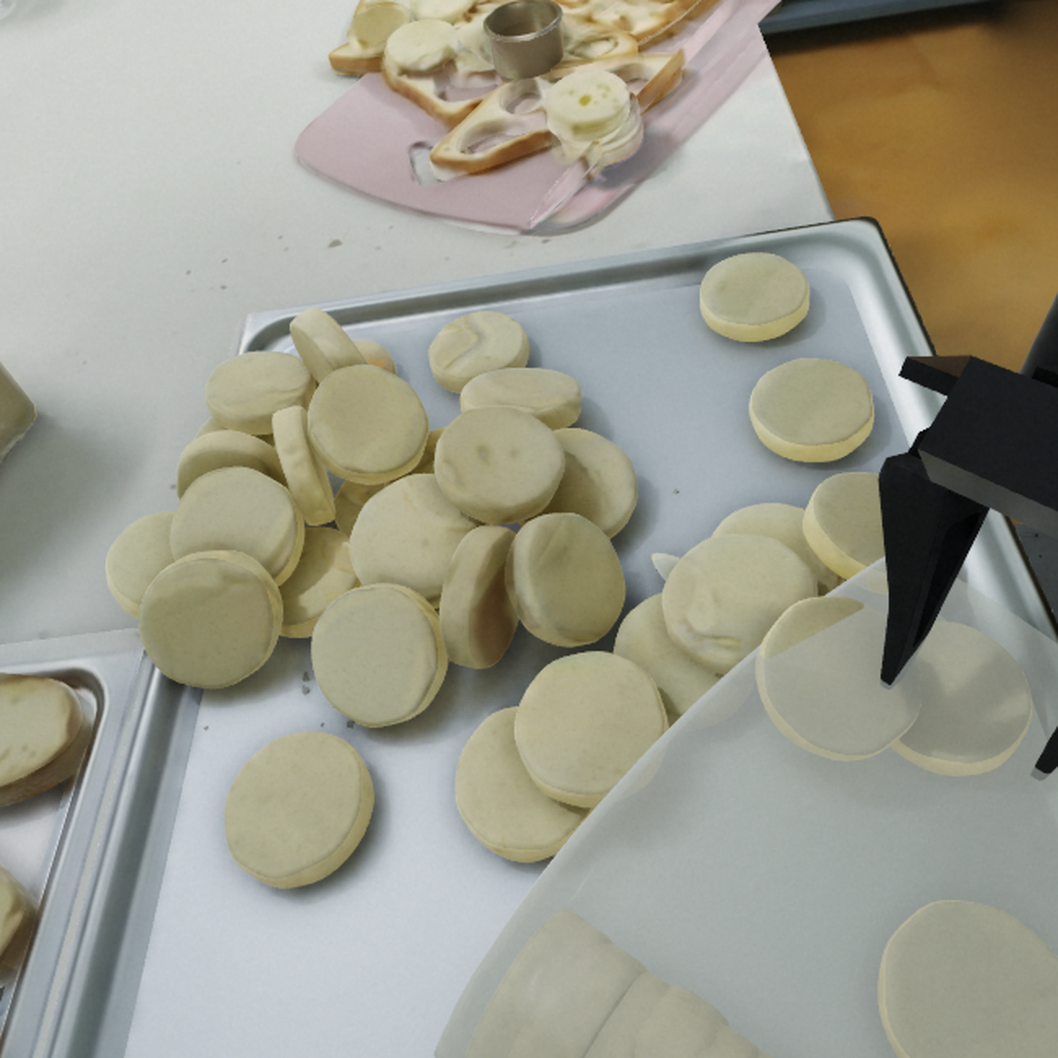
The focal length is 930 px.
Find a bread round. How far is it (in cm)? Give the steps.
Position in the image: (822, 611)
Edge pixels: (761, 642), (845, 597)
Apparent span = sqrt((845 - 761)**2 + (642 - 597)**2) = 95 px
Real span ~ 3.3 cm
Depth = focal length * real span / apparent span = 930 * 3.3 / 95 = 32.3 cm
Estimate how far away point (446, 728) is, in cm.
35.1
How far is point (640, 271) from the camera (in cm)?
49.0
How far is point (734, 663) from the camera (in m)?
0.323
